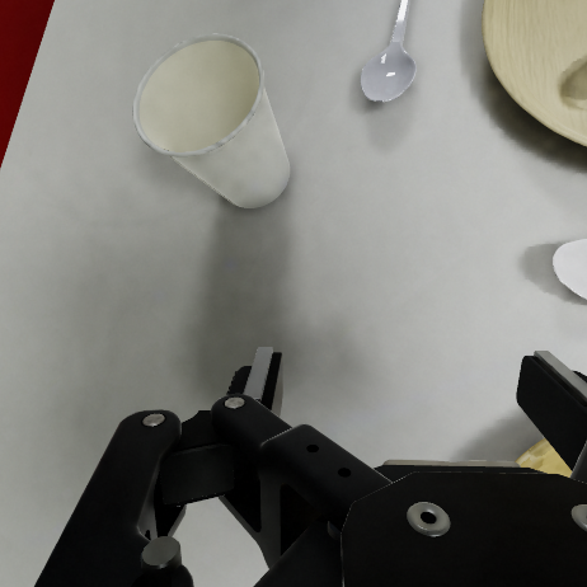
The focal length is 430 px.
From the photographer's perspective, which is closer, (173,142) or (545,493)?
(545,493)

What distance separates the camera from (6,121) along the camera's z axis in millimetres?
527

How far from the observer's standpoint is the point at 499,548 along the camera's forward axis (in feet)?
0.196

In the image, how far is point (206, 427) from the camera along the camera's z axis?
0.366 feet

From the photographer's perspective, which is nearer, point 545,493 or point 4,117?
point 545,493

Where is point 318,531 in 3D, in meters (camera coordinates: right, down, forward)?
(0.005, 0.041, 0.076)

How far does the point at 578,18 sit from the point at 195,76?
0.255 meters

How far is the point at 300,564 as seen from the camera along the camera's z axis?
7.0 centimetres

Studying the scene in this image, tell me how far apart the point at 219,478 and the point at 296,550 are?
0.038 meters

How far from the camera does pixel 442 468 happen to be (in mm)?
90

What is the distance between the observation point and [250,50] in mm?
234

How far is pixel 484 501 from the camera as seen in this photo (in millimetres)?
68

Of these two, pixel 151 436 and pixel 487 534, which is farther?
pixel 151 436

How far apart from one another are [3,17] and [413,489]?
0.665 m

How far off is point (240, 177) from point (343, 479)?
0.710 feet

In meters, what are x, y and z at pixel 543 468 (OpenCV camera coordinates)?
(0.124, 0.086, 0.207)

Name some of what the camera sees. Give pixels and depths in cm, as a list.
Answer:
- white cup (191, 80): 26.9 cm

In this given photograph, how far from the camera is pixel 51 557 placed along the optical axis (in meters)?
0.071
